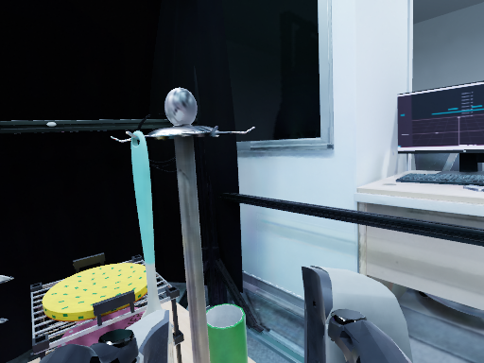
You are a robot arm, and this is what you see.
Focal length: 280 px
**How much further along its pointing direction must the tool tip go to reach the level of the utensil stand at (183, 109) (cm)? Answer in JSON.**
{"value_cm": 12.6}

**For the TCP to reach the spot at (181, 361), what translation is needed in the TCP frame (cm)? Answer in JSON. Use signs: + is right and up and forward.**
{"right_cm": -9.5, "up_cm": -19.2, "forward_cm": 35.8}

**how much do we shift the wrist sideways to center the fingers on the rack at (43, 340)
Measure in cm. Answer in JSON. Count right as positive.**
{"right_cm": -23.3}

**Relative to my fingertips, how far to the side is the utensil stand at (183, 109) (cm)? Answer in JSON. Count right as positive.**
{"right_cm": -5.0}

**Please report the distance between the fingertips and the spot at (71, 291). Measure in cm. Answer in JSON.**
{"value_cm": 42.4}

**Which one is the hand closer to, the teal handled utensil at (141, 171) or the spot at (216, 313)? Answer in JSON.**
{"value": "teal handled utensil at (141, 171)"}

